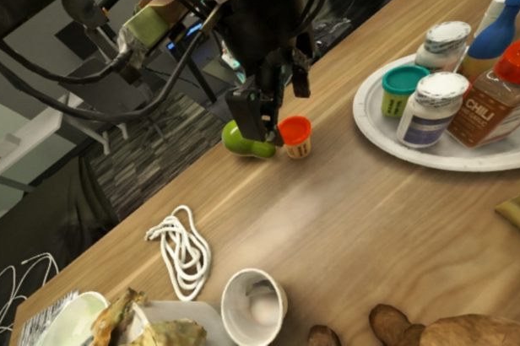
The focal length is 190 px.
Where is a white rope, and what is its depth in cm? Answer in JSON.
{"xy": [205, 251], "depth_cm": 28.3}
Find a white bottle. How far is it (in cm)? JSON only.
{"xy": [415, 121], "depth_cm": 22.3}
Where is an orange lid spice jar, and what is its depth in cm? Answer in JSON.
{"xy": [491, 95], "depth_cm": 18.4}
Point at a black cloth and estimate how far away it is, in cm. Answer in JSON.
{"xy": [46, 227], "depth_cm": 69.3}
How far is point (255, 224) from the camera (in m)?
0.287
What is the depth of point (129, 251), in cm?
35.4
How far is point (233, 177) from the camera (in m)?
0.348
